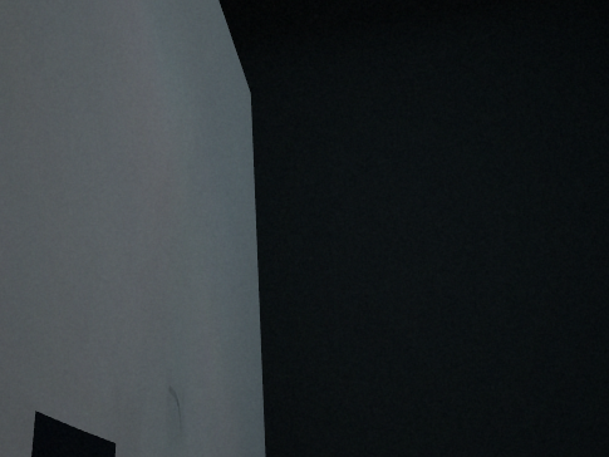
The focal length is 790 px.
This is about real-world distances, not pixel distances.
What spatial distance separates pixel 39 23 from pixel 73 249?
11.5cm

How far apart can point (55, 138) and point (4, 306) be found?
106 millimetres

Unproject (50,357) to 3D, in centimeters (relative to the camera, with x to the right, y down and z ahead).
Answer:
(-11.7, 5.9, 36.5)

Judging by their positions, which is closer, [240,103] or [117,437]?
[117,437]

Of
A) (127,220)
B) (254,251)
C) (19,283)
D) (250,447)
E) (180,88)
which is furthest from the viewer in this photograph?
(254,251)

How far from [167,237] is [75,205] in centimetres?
17.7

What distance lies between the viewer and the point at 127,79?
0.53 metres

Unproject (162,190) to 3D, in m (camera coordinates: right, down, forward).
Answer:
(-0.106, -0.029, 0.591)

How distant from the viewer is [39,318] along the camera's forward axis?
35.8 centimetres

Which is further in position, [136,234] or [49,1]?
[136,234]

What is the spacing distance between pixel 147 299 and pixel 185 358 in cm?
9.7

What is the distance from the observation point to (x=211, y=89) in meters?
0.82

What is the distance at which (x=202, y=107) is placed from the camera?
0.77 meters

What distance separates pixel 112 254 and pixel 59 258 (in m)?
0.08

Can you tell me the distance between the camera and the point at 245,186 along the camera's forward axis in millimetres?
979

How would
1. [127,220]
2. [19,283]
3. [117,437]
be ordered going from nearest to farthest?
[19,283]
[117,437]
[127,220]

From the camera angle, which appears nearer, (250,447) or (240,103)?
(250,447)

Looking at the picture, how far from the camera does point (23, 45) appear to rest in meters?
0.37

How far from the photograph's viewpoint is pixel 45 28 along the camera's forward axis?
1.311 feet

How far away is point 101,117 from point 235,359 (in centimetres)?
38.8

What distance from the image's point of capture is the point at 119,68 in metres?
0.52

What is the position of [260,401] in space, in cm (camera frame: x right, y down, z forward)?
(-5.1, 20.0, 92.2)

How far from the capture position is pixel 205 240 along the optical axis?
718 millimetres
